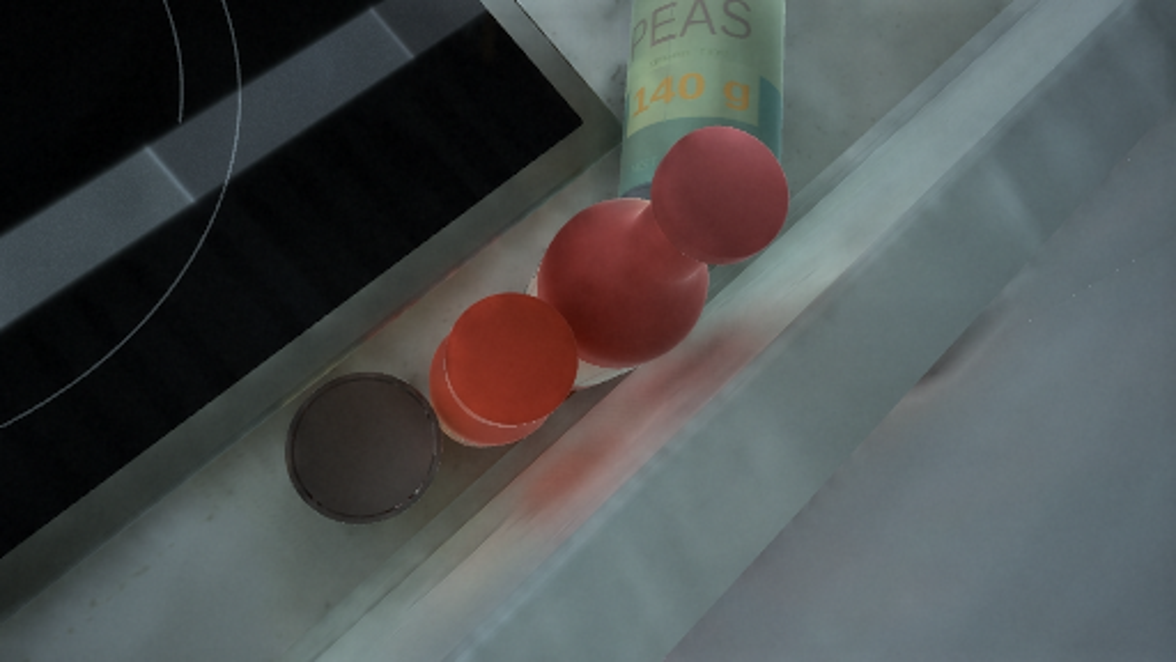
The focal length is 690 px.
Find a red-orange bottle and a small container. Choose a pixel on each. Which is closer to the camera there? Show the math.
Red-orange bottle: pixel (488, 345), depth ≈ 10.4 cm
Small container: pixel (370, 419), depth ≈ 12.8 cm
Comparison: 10.4 < 12.8
Closer: red-orange bottle
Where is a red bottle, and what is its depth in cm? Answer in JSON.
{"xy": [713, 212], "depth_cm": 8.5}
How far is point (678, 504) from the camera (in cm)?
8.5
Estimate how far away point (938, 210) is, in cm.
10.1
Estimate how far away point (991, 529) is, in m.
0.059
